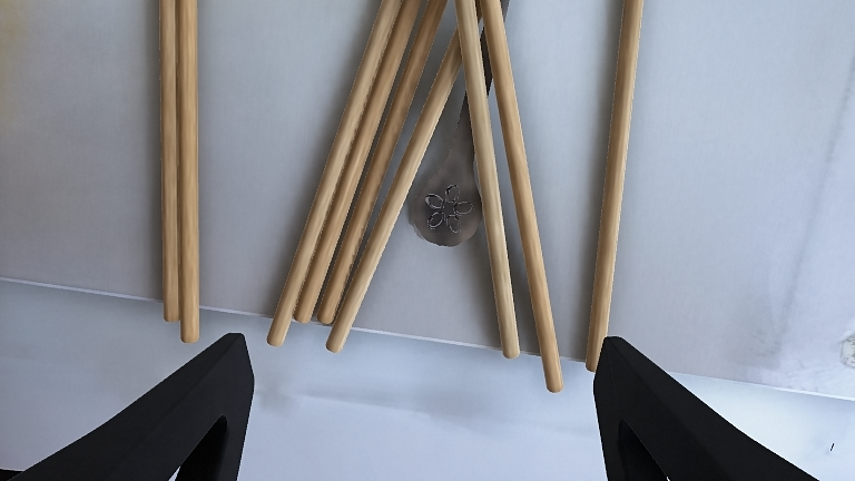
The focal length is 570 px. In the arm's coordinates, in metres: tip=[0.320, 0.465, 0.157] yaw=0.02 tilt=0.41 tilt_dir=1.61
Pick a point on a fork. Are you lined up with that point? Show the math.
Fork: pixel (440, 206)
Spot straight below the gripper: (429, 241)
Error right in the image ≈ 0.004 m
Error up in the image ≈ 0.014 m
Image right, in the arm's axes = (cos(yaw), sin(yaw)) = (cos(0.02), sin(0.02)) = (1.000, 0.020)
Image up, in the arm's axes = (-sin(yaw), cos(yaw)) = (-0.020, 1.000)
Move = error right × image right + error up × image up = 0.004 × (1.000, 0.020) + 0.014 × (-0.020, 1.000) = (0.004, 0.014) m
New position = tip + move = (0.320, 0.465) + (0.004, 0.014) = (0.324, 0.479) m
Length of the move = √(0.004² + 0.014²) = 0.015 m
Lined up (within 0.02 m)? 0.015 < 0.02, so yes
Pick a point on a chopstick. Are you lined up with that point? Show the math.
Chopstick: pixel (489, 15)
Spot straight below the gripper: (429, 241)
Error right in the image ≈ 0.020 m
Error up in the image ≈ 0.081 m
Image right, in the arm's axes = (cos(yaw), sin(yaw)) = (cos(0.02), sin(0.02)) = (1.000, 0.020)
Image up, in the arm's axes = (-sin(yaw), cos(yaw)) = (-0.020, 1.000)
Move = error right × image right + error up × image up = 0.020 × (1.000, 0.020) + 0.081 × (-0.020, 1.000) = (0.018, 0.081) m
New position = tip + move = (0.320, 0.465) + (0.018, 0.081) = (0.338, 0.546) m
Length of the move = √(0.018² + 0.081²) = 0.083 m
Lined up (within 0.02 m)? 0.083 ≥ 0.02, so no
